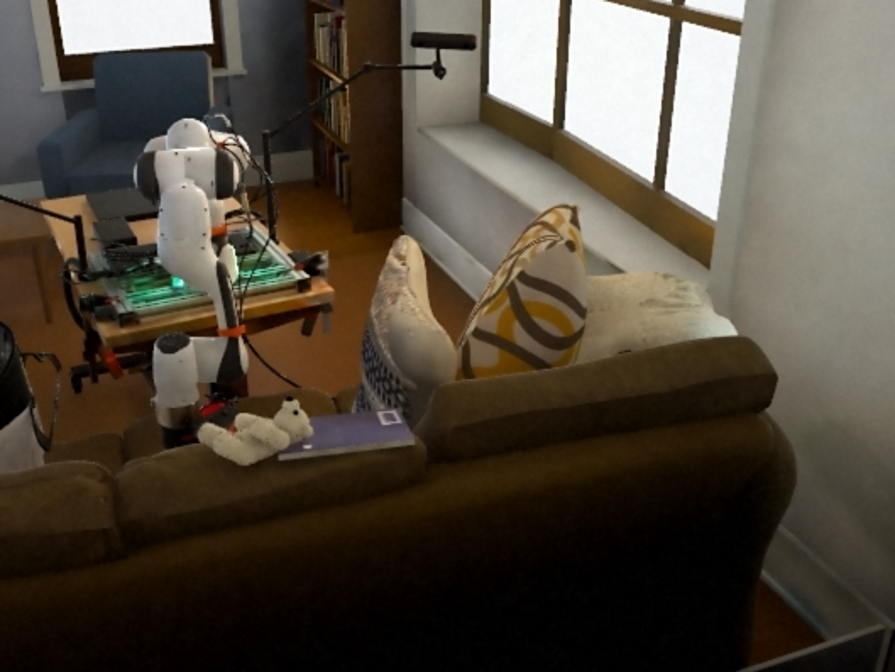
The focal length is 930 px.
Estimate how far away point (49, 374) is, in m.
3.616
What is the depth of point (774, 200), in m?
2.265
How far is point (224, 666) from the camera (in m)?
1.584
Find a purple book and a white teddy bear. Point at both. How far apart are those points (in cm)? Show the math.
Purple book: at (332, 440), depth ≈ 157.6 cm
White teddy bear: at (244, 444), depth ≈ 151.2 cm
Offset in the image plane ≈ 14.0 cm
Depth offset = 157.6 − 151.2 = 6.4 cm
Total distance = √(offset in the image plane² + depth offset²) = √(14.0² + 6.4²) = 15.4 cm
